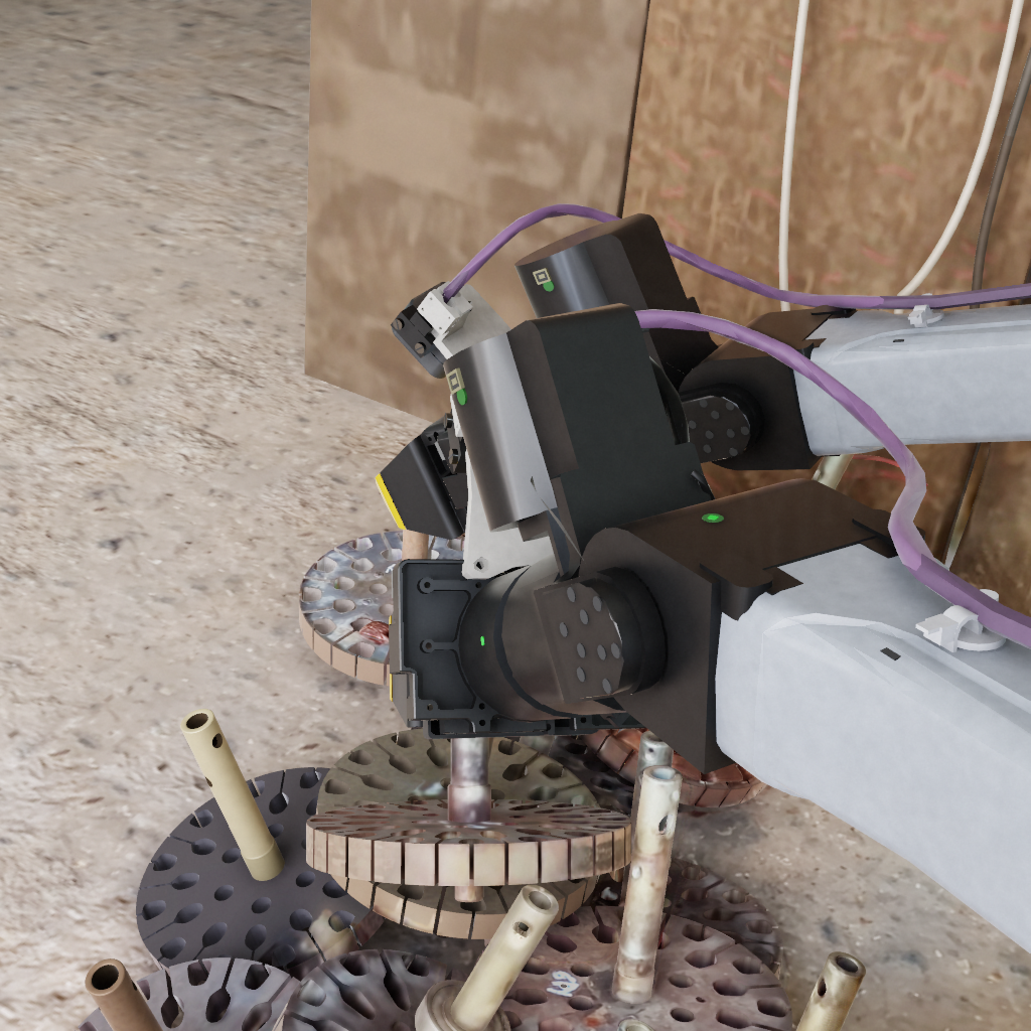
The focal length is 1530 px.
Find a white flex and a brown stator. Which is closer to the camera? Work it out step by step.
White flex: pixel (1002, 74), depth ≈ 81.1 cm
Brown stator: pixel (425, 850), depth ≈ 58.9 cm
Depths: 58.9 < 81.1
Closer to the camera: brown stator
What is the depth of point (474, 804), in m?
0.648
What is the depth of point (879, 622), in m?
0.368
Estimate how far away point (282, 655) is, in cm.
94.1
